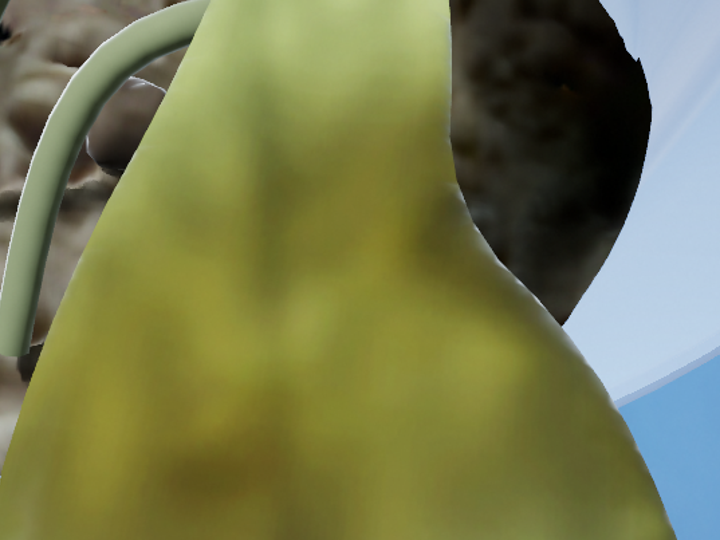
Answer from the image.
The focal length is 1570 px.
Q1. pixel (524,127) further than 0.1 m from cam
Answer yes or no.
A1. Yes

